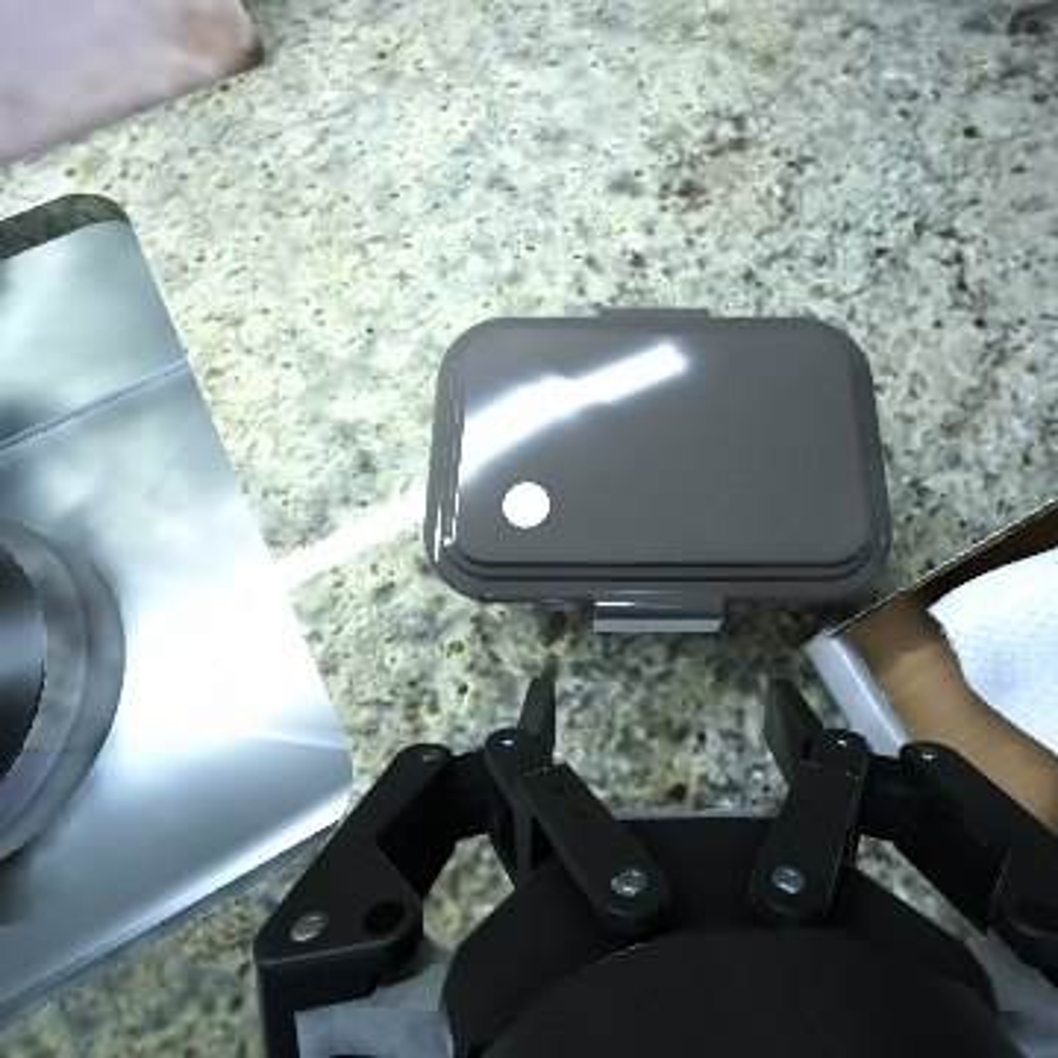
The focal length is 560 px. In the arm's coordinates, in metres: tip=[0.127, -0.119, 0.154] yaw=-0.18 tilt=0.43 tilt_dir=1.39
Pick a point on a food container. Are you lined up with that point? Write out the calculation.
Food container: at (536, 495)
Going straight down, the gripper lands at: (645, 688)
Offset right in the picture: about -0.045 m
Offset up in the picture: about 0.072 m
Picture right, in the arm's axes = (cos(yaw), sin(yaw)) = (cos(-0.18), sin(-0.18)) = (0.984, -0.179)
Picture up, in the arm's axes = (-sin(yaw), cos(yaw)) = (0.179, 0.984)
Move = offset right * picture right + offset up * picture up = -0.045 * (0.984, -0.179) + 0.072 * (0.179, 0.984) = (-0.031, 0.079) m
Goal = tip + move = (0.127, -0.119) + (-0.031, 0.079) = (0.096, -0.040) m
Length of the move = sqrt((-0.031)^2 + 0.079^2) = 0.085 m
Lined up (within 0.02 m)? 0.085 >= 0.02, so no
